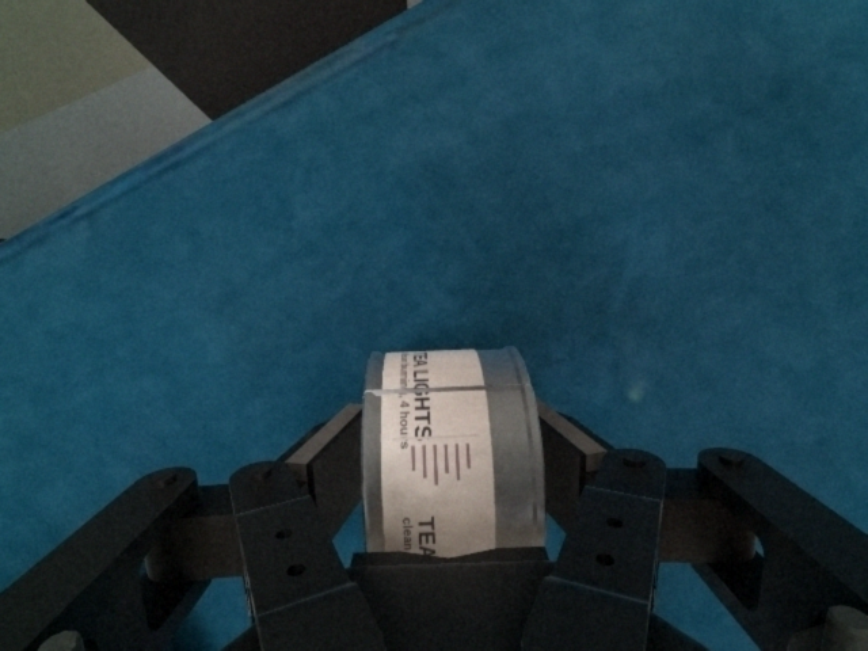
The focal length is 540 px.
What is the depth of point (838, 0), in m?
0.183
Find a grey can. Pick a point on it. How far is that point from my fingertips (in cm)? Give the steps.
Where the fingertips would meet: at (443, 432), depth ≈ 15.2 cm
Grey can: at (399, 370), depth ≈ 12.4 cm
Forward = object depth − fingertip depth = 12.4 − 15.2 = -2.8 cm
Right of the fingertips ≈ -1.1 cm
Down from the fingertips ≈ -2.0 cm
Straight-line distance = √(forward² + right² + down²) = √((-2.8)² + (-1.1)² + (-2.0)²) = 3.6 cm
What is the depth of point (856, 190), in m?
0.184
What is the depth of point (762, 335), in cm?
18.3
